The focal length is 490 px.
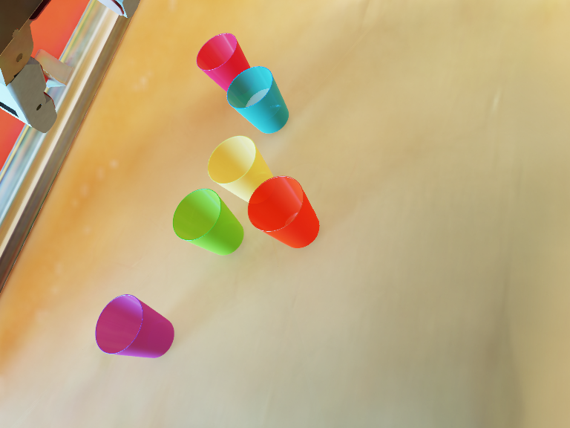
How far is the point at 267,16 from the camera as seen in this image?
36.26 inches

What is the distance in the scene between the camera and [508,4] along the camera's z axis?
2.275 ft

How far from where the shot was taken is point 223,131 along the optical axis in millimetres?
832

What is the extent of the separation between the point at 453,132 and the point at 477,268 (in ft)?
0.627

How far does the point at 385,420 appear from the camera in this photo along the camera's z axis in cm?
52.1

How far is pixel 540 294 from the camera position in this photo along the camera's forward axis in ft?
1.675

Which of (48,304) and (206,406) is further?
(48,304)

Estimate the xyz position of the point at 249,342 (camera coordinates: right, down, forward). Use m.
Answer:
(-0.047, 0.166, 0.633)

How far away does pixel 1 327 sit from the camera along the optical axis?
0.855 metres

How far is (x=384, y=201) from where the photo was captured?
638 millimetres

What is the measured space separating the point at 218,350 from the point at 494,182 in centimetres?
40.9

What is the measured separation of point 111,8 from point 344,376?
1.463 ft

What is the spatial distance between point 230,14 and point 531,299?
0.768 metres

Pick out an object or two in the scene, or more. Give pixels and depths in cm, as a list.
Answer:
- red plastic cup (295, 222): 58.8 cm
- pinkish-red plastic cup (221, 49): 83.7 cm
- yellow plastic cup (244, 163): 73.4 cm
- green plastic cup (193, 217): 70.0 cm
- purple plastic cup (129, 322): 68.5 cm
- teal plastic cup (272, 116): 73.7 cm

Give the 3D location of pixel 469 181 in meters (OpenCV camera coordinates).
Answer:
(0.227, -0.040, 0.600)

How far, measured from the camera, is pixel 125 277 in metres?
0.780

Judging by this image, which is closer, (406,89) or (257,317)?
(257,317)

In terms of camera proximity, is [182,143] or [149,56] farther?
[149,56]
